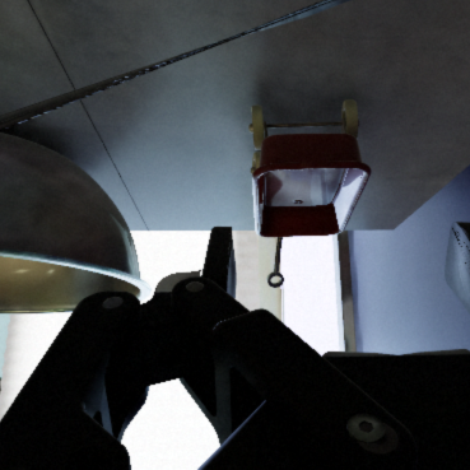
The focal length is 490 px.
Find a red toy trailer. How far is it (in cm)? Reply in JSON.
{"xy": [306, 194], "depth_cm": 27.8}
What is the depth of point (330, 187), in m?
0.268
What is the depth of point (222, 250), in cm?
14.1
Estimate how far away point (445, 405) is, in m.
0.083
